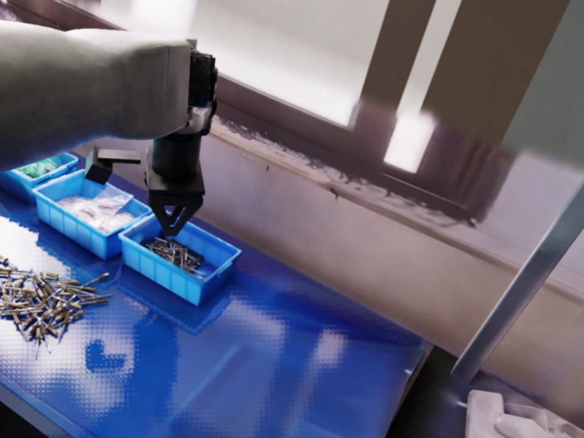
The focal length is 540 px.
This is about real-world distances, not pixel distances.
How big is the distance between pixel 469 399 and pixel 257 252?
15.31 inches

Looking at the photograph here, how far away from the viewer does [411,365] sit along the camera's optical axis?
0.754m

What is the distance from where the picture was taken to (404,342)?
2.586 feet

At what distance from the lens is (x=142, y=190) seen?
953 millimetres

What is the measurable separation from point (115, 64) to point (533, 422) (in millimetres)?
682

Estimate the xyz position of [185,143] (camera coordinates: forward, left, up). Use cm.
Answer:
(64.9, 12.4, 8.8)

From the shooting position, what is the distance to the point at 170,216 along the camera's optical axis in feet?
2.477

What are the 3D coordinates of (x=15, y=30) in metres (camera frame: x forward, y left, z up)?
(0.380, 0.187, 0.128)

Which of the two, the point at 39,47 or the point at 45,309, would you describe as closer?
the point at 39,47

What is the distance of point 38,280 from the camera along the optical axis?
2.394 ft

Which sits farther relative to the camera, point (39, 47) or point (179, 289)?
point (179, 289)

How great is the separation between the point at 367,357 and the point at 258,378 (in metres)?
0.160

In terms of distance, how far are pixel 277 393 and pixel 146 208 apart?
0.343 metres

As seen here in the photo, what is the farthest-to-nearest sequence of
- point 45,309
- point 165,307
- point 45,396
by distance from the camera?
1. point 165,307
2. point 45,309
3. point 45,396

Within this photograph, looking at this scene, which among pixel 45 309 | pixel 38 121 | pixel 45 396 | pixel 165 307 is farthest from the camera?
pixel 165 307

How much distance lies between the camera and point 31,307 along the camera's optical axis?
683mm

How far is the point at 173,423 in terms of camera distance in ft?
2.001

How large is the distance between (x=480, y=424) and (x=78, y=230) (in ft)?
2.032

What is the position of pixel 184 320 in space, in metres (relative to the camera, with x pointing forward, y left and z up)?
(0.734, 0.143, -0.136)

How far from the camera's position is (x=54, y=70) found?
387mm

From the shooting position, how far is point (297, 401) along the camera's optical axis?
0.667 meters

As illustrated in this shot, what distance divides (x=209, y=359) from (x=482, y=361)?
0.390m

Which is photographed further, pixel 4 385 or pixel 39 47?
pixel 4 385
